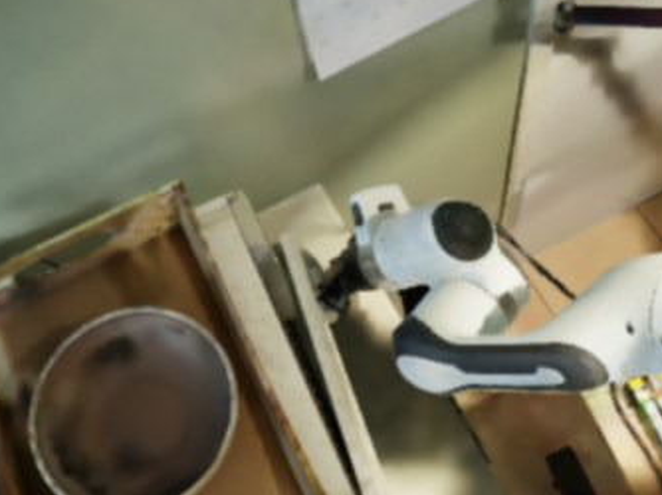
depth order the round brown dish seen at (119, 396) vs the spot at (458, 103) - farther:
spot at (458, 103)
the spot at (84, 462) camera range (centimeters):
96.6
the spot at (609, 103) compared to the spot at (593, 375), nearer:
spot at (593, 375)
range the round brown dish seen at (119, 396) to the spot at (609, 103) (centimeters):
124.0
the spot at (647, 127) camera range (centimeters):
199.8
